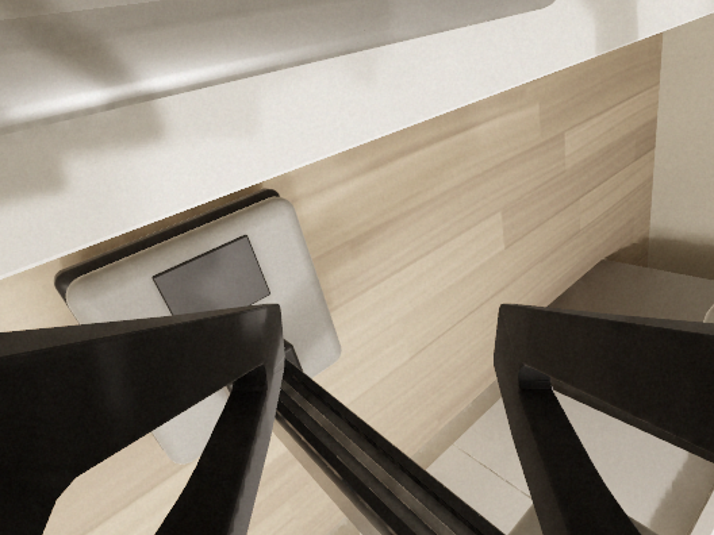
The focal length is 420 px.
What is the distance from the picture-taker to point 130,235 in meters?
0.956

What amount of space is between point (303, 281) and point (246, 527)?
0.949 metres

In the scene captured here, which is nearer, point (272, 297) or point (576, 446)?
point (576, 446)

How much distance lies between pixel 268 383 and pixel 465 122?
1575 millimetres

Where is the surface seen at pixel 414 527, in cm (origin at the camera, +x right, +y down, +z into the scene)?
(7.3, 32.2, 51.7)

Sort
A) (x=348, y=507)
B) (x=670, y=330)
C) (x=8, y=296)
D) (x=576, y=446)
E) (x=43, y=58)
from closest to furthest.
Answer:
(x=670, y=330) → (x=576, y=446) → (x=43, y=58) → (x=348, y=507) → (x=8, y=296)

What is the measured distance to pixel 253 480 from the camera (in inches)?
2.72

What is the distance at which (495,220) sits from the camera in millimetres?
1725

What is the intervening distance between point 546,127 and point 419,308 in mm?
984

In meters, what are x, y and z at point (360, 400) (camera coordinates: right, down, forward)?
(0.017, 0.469, 1.484)

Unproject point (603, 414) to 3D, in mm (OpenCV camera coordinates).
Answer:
(992, 588, 1647)

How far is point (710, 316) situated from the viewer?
0.331 meters

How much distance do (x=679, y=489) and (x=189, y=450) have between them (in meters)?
1.501

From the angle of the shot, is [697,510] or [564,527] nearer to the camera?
[564,527]

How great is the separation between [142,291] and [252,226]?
243 millimetres

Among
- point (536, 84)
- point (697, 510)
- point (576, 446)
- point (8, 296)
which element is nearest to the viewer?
point (576, 446)

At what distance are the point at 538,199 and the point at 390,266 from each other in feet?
2.925

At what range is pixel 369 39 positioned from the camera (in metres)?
0.172

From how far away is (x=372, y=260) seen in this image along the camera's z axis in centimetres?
138.0

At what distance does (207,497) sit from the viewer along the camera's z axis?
62 millimetres

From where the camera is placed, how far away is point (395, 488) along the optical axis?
555 millimetres

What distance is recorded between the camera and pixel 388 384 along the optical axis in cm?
155.3

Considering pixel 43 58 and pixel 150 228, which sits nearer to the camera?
pixel 43 58
